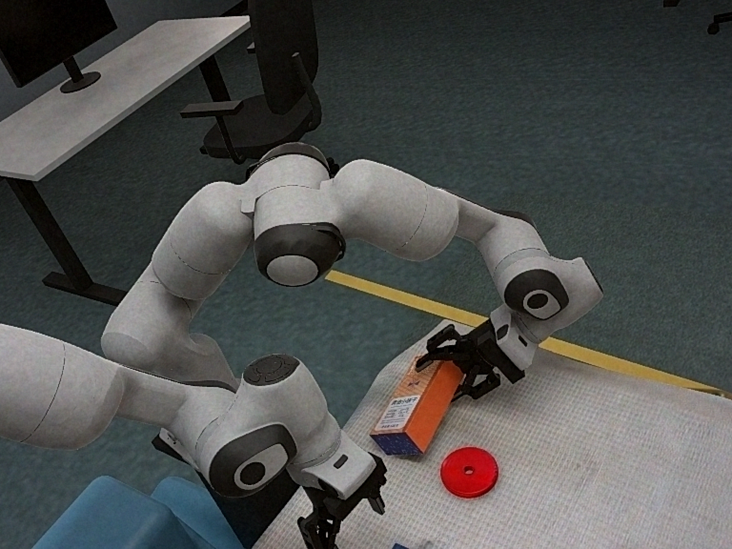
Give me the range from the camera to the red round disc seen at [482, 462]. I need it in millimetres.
Estimated at 1190 millimetres.
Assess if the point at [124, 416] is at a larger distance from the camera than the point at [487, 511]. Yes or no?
No
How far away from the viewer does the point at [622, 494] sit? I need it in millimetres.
1106 millimetres from the camera.
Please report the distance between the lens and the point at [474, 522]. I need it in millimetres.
It's roughly 1126 millimetres from the lens.
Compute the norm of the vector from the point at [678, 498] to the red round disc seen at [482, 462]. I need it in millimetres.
Around 291 millimetres, point to point.
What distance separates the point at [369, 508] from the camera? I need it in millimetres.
Roughly 1186 millimetres.
